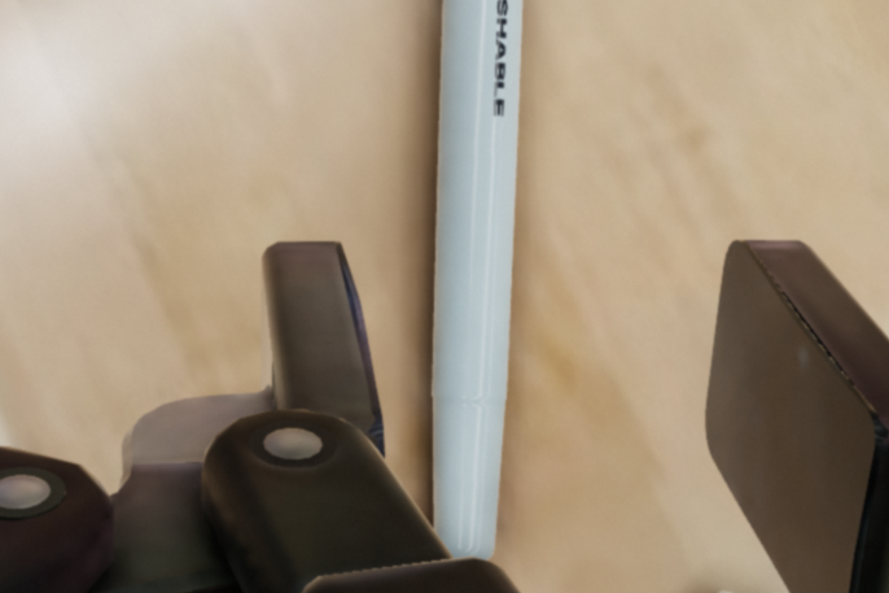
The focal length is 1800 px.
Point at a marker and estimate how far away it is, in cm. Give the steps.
Position in the image: (463, 191)
Endpoints: (436, 206), (514, 209)
Size in the image = sqrt((514 - 436)**2 + (209 - 206)**2) = 78 px
True size ~ 1.0 cm
Distance = focal length * true size / size in the image = 1800 * 1.0 / 78 = 23.1 cm
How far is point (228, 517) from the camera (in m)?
0.115
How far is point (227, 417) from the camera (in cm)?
13.6
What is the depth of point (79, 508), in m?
0.114
